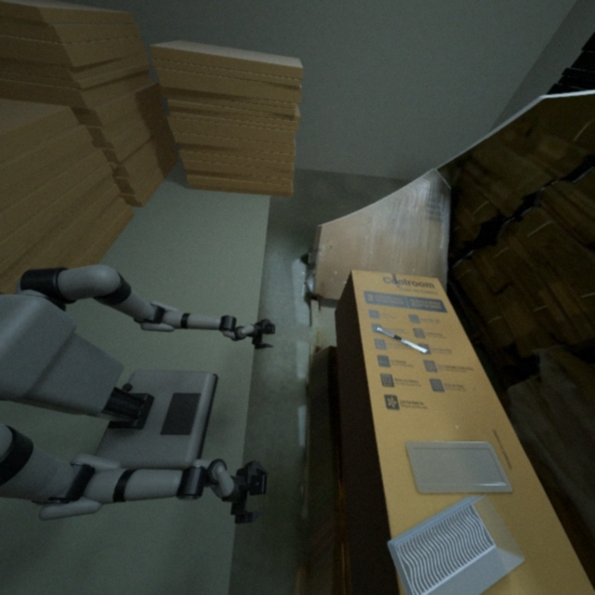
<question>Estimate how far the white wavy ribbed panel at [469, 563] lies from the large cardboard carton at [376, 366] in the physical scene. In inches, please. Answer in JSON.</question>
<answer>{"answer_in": 18.7}</answer>
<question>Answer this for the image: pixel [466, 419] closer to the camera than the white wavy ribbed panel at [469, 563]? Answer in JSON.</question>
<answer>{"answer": false}</answer>
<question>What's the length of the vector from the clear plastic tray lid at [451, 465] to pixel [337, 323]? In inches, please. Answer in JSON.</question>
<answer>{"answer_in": 29.9}</answer>
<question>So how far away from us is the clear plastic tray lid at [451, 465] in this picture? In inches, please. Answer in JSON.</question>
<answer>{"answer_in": 23.8}</answer>
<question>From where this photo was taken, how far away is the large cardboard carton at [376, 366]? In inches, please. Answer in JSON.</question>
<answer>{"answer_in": 30.3}</answer>
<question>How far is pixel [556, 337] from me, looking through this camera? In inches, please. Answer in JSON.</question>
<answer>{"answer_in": 47.2}</answer>
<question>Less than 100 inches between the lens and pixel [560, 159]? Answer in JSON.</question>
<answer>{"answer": true}</answer>
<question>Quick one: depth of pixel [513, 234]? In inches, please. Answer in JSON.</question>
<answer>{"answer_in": 57.4}</answer>
